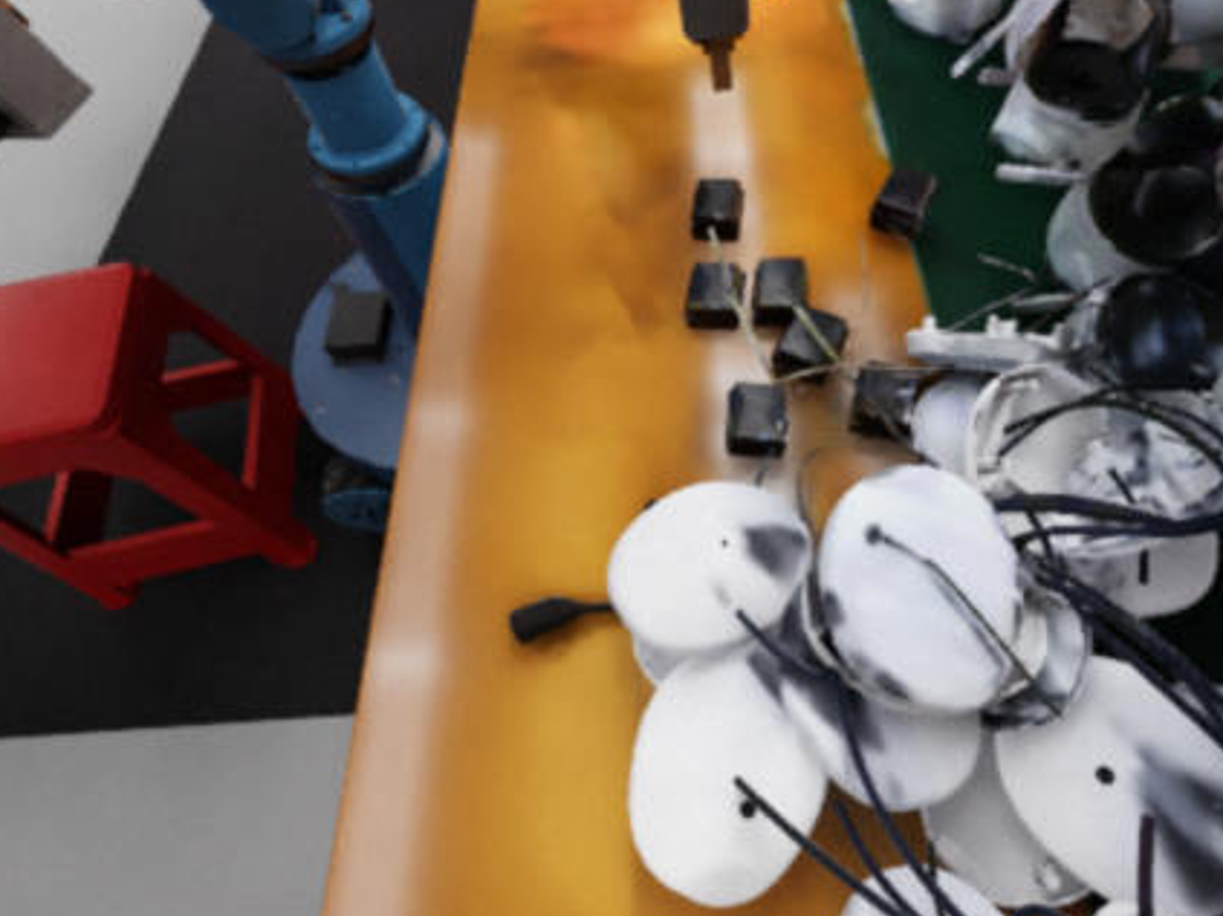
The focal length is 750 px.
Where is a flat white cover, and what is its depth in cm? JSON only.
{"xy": [677, 553], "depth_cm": 44.8}
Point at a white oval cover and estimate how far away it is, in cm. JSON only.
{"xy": [906, 657], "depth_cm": 35.5}
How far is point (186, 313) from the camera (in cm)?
114.4
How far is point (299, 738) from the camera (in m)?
1.165
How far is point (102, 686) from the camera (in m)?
1.218
